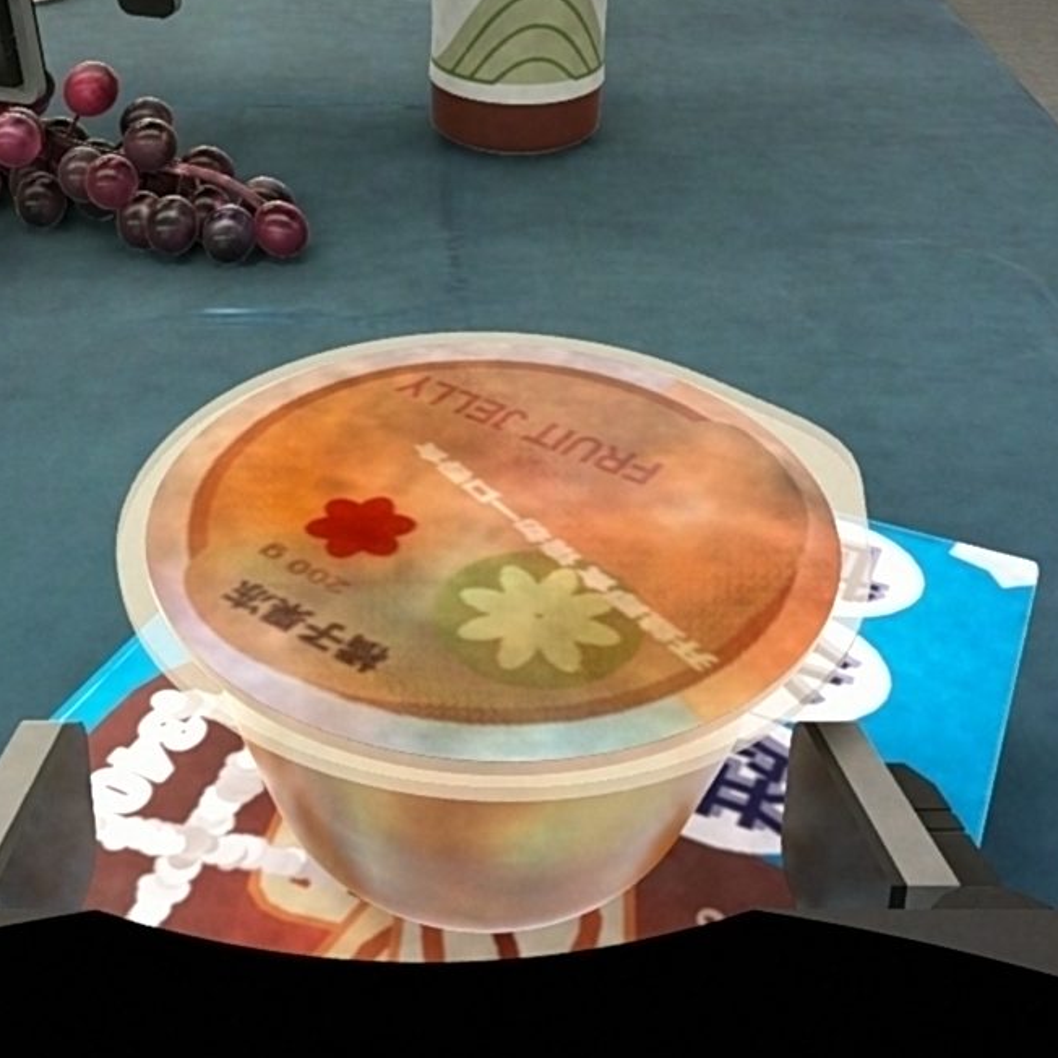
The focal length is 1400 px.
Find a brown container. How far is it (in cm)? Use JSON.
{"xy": [533, 88], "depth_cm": 51.8}
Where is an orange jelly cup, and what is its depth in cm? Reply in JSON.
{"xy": [562, 677], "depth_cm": 14.9}
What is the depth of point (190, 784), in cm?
21.1
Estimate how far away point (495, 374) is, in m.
0.20
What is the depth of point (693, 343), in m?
0.42
